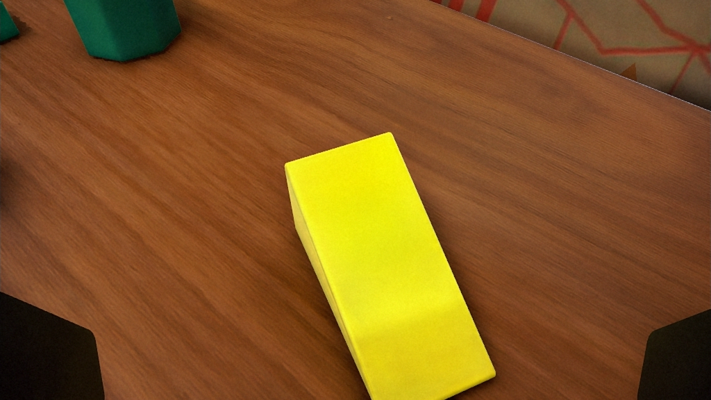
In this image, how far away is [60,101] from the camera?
0.608 ft

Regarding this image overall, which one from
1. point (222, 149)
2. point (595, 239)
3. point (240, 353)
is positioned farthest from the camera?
point (222, 149)

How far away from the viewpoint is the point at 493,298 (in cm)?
13.1

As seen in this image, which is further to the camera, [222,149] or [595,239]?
[222,149]

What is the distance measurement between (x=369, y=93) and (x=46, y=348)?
0.15 m

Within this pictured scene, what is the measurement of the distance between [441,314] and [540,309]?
29 mm

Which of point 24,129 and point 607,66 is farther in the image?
point 607,66

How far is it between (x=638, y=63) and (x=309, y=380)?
0.18 meters

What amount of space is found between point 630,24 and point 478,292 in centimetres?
13.9

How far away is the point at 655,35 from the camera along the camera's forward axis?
19.6cm

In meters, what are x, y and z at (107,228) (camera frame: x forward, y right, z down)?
(0.147, -0.072, 0.008)

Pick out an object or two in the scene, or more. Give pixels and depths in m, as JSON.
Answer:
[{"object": "yellow triangular block", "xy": [380, 298], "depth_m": 0.117}]

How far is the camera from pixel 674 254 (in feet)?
0.46

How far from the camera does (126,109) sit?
0.597 ft

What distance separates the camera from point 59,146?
169 mm

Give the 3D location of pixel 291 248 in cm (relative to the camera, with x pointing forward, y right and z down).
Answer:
(14.2, -1.8, 1.4)

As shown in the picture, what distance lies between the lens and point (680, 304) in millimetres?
130

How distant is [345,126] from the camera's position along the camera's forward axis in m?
0.17
